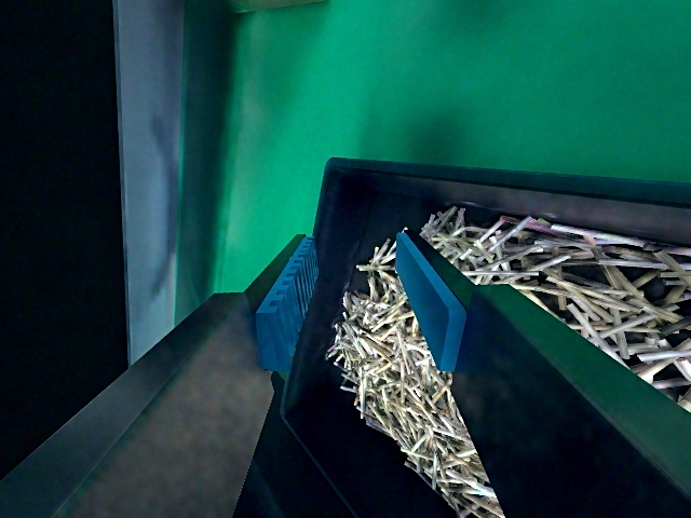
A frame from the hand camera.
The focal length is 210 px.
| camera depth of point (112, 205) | 48.6 centimetres |
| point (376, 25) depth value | 13.1 centimetres |
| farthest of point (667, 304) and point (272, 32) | point (272, 32) |
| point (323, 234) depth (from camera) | 11.9 centimetres |
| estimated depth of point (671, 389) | 7.0 centimetres |
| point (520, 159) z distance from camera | 9.3 centimetres |
